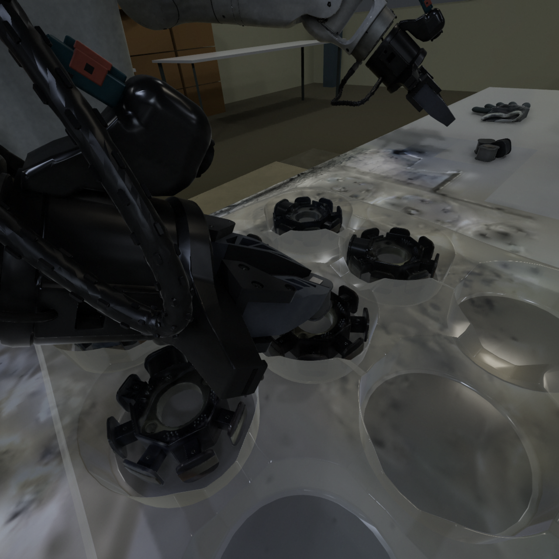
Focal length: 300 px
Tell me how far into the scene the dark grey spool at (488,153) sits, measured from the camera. Approx. 0.51 meters
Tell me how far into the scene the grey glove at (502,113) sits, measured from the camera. Approx. 0.68 meters
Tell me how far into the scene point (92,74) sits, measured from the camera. Approx. 0.10 meters
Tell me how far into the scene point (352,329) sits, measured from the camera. Approx. 0.24 meters
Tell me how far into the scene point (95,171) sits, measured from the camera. Approx. 0.06 meters
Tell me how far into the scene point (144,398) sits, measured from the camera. Approx. 0.20 meters
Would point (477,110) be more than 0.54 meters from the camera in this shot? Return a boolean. True
